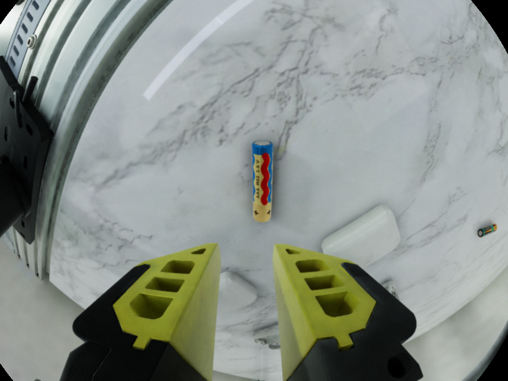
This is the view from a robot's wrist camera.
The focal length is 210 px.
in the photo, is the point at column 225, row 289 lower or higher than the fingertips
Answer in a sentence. The point at column 225, row 289 is lower in the photo.
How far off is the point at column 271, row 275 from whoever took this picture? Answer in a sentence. It's 15.2 cm away.
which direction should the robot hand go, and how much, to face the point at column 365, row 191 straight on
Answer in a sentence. Slide 7.2 cm right and 1.8 cm up.
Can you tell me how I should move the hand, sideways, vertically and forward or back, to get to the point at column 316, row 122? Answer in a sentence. The move is 3.4 cm right, 5.6 cm up and 2.6 cm forward.
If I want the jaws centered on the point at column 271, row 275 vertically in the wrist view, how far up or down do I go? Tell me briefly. Target offset 5.9 cm down.
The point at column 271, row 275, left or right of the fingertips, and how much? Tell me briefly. Looks like 2.0 cm right.
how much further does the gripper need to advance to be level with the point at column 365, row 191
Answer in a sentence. That'd be 2.5 cm.
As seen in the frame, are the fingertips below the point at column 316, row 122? Yes.
